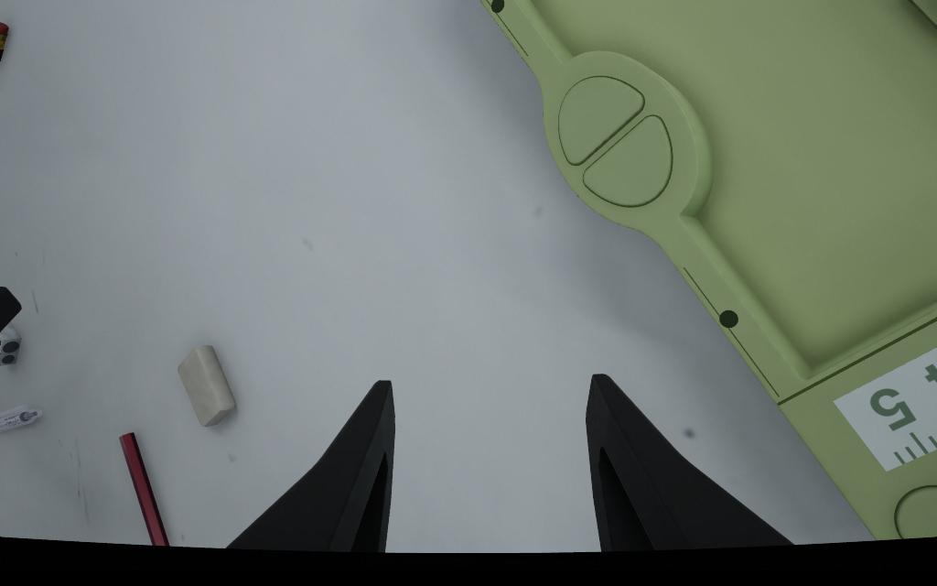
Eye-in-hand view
> How far must I push the gripper forward so the fingertips line up with the red pencil at (144, 484)? Round it.
About 14 cm.
> Give the straight-line distance between the eraser and the tool tip. Round it.
About 24 cm straight-line.
> I need to know whether point (755, 180) is less than 4.2 cm from the hand's fingertips. Answer yes or no.
No.
> How far across, left or right, is the red pencil at (144, 484) from the jaws? Round it.
It comes to 20 cm left.
> Is my end effector aligned on point (813, 124) inside 4 cm? Answer yes or no.
No.
> Which direction, left or right, aligns the end effector with point (607, 4)?
From what I can see, right.
> remaining end effector advance to point (607, 4)? Round it.
10 cm forward.
